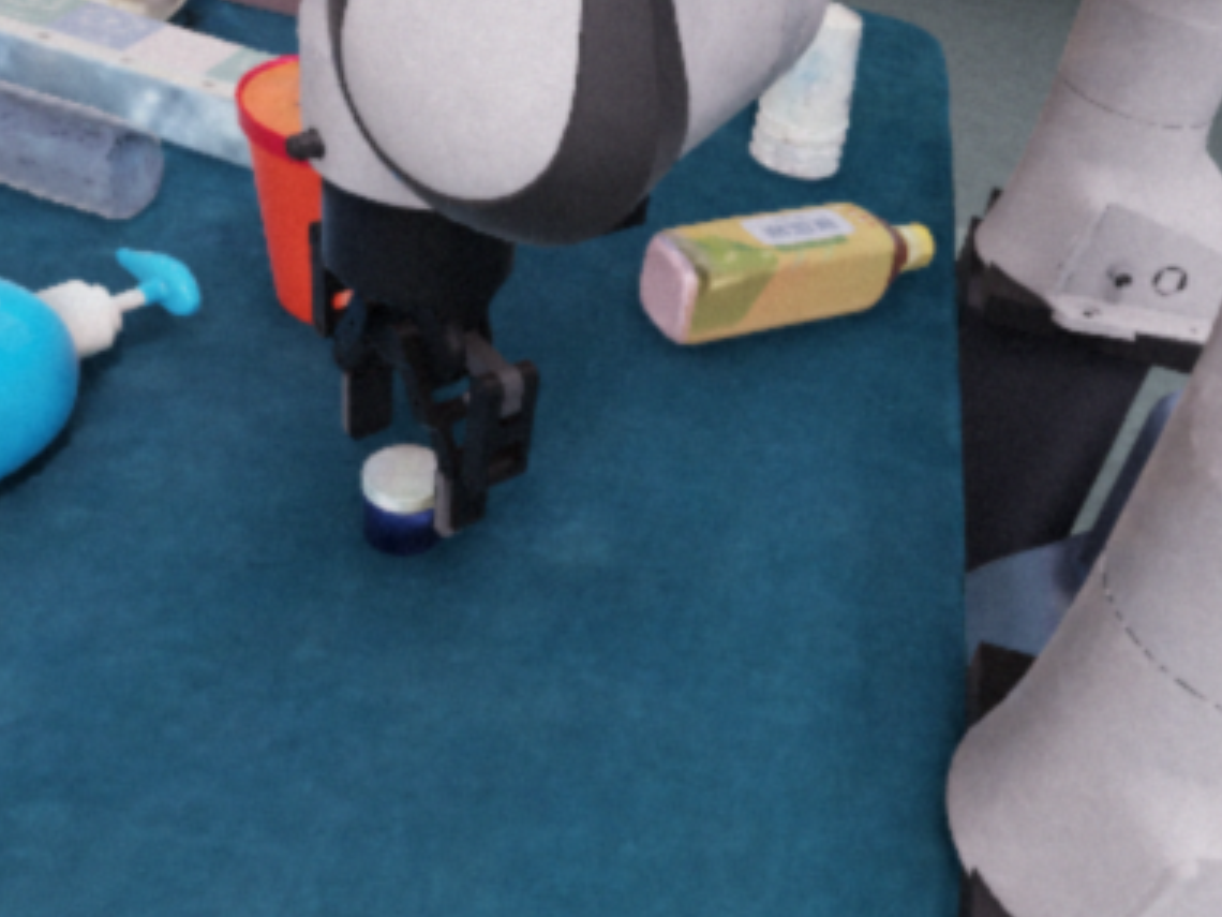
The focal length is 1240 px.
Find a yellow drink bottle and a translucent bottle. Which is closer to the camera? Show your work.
Yellow drink bottle: pixel (853, 271), depth ≈ 80.0 cm
Translucent bottle: pixel (110, 185), depth ≈ 71.2 cm
Comparison: 71.2 < 80.0
Answer: translucent bottle
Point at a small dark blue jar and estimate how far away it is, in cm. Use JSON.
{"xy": [406, 538], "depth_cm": 57.3}
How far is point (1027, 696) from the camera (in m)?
0.487
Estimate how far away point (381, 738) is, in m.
0.503
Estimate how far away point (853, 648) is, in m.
0.598
